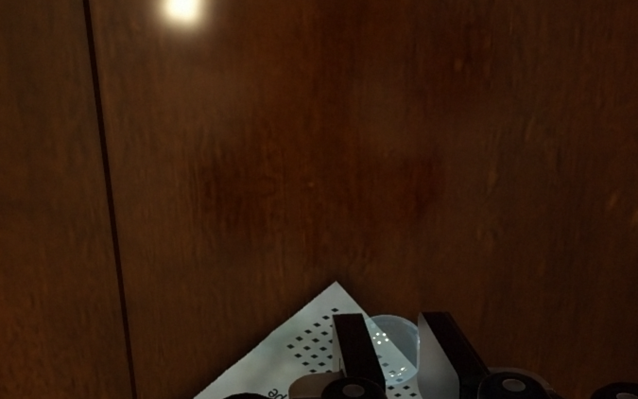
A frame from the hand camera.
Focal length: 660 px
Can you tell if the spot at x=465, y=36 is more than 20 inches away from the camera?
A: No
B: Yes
A
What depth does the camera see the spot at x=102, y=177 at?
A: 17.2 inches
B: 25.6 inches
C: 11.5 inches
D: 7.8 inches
D
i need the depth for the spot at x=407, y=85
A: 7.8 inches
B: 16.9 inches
A
